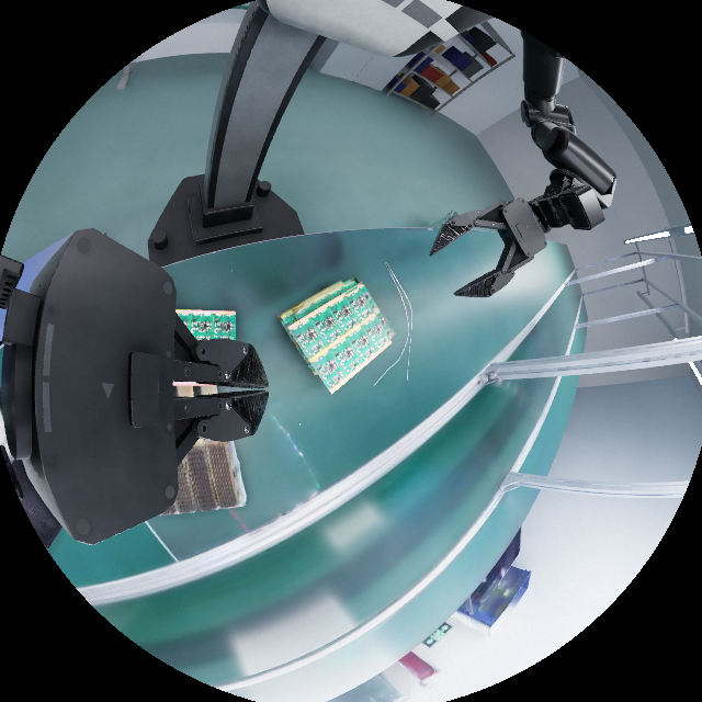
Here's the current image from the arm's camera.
Between point (353, 584) and point (231, 501), the more distant from the lens is point (353, 584).
Between point (161, 168) and point (330, 252), the more distant from the lens is point (161, 168).
Between point (393, 399) and point (193, 433), the more distant from the lens is point (393, 399).
The estimated distance from point (256, 85) to point (193, 433) is 22.9 in.
The z-distance from the camera to point (256, 85) is 10.1 in.
From point (161, 168) to point (231, 501) it is 61.2 in.
The Euclidean distance from point (393, 399) to point (353, 584) measures 14.9 in.
